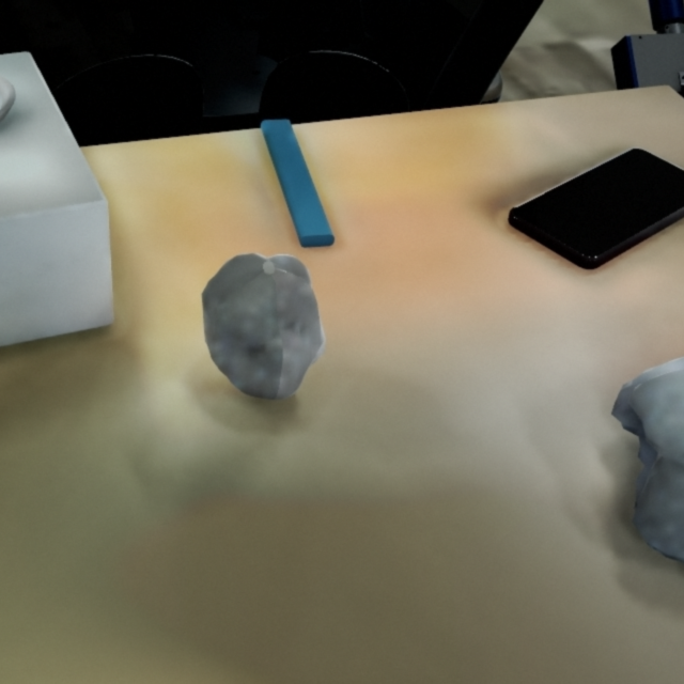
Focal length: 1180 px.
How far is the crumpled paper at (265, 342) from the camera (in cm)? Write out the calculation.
Physical span ≈ 8.0 cm
Edges: (245, 253), (279, 399)
Apparent span = √((279 − 245)² + (399 − 253)²) = 150 px
Depth = focal length × physical span / apparent span = 1180 × 8.0 / 150 = 62.9 cm
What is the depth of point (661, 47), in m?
1.482
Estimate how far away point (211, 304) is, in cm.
59.9
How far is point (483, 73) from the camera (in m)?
0.966
